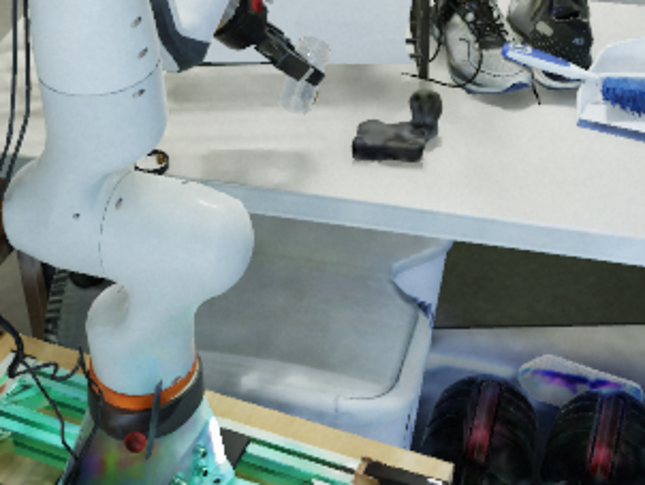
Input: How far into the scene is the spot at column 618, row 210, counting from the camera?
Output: I'd estimate 1.7 meters.
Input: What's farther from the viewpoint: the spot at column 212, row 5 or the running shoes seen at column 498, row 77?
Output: I'd go with the running shoes seen at column 498, row 77.
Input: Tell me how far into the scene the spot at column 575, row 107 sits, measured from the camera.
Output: 1.9 meters, roughly.
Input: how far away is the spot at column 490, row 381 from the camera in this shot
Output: Its depth is about 2.3 meters.
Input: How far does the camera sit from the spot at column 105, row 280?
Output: The camera is 2.0 meters from the spot at column 105, row 280.
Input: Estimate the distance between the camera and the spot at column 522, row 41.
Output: The camera is 2.0 meters from the spot at column 522, row 41.
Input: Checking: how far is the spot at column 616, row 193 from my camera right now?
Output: About 1.7 meters from the camera.
